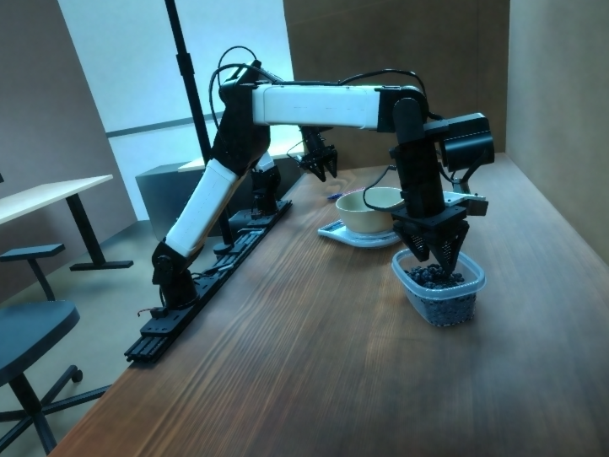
Of the spot at pixel (185, 206) and the clear plastic container located at (450, 294), which has the smaller depth? clear plastic container located at (450, 294)
Of the spot at pixel (600, 73) and the spot at pixel (239, 237), which has the smaller depth? spot at pixel (600, 73)
Of the spot at pixel (241, 313) and the spot at pixel (126, 402), which has the smaller depth? spot at pixel (126, 402)
Compute the depth of the spot at pixel (256, 235) in camera coordinates. Use m. 1.090
Checking: how far is the spot at pixel (547, 183) from my camera right now, in m? 1.003
how far is the spot at pixel (600, 73) from the clear plastic container located at (450, 294) in real life
Use m. 0.492
